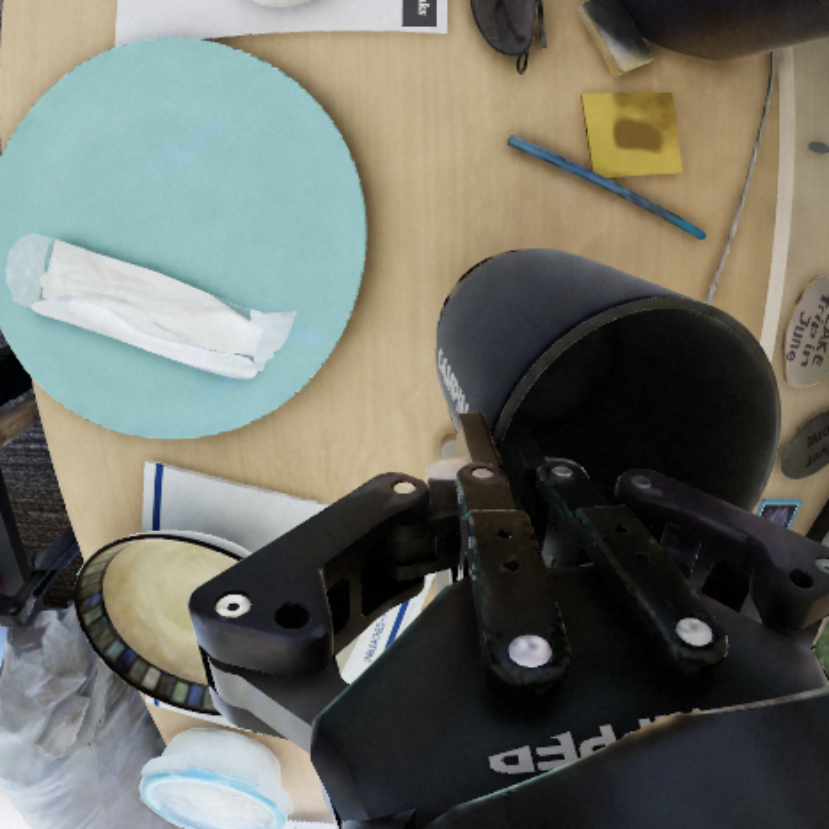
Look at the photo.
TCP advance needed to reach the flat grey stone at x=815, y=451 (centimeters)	16
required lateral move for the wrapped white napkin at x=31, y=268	left
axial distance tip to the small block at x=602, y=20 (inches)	7
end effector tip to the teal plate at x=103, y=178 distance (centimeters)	30
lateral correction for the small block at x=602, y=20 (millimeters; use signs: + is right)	+108
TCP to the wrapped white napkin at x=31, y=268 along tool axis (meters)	0.18
